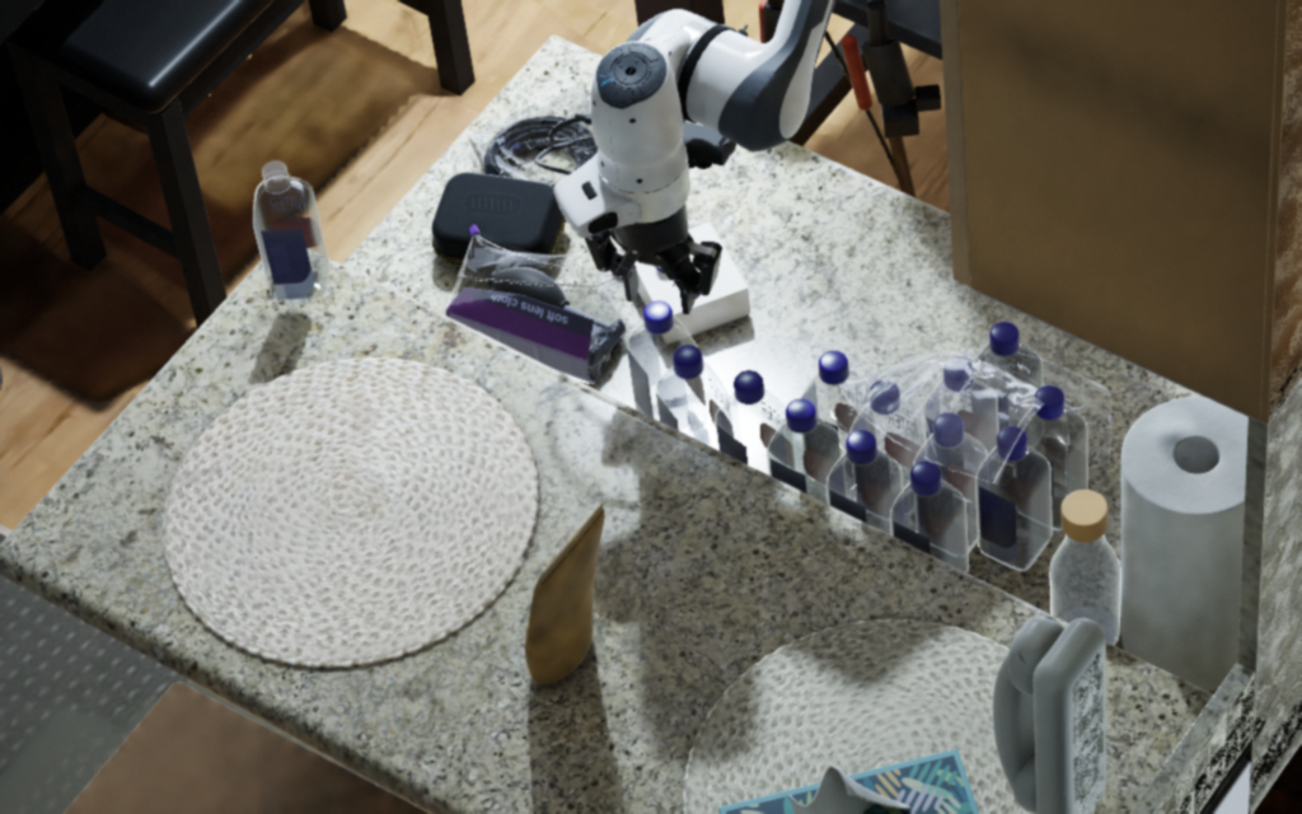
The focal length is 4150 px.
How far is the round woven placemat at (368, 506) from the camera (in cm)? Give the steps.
Physical size ≈ 38.4 cm
Opposite edges: (170, 572), (532, 452)
Size in pixels = √((532 − 170)² + (572 − 452)²) = 381 px
Distance from the camera = focal length × physical size ÷ size in pixels = 4150 × 38.4 ÷ 381 = 418.3 cm
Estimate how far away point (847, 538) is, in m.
4.112
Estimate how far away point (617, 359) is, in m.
4.431
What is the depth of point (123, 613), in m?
4.134
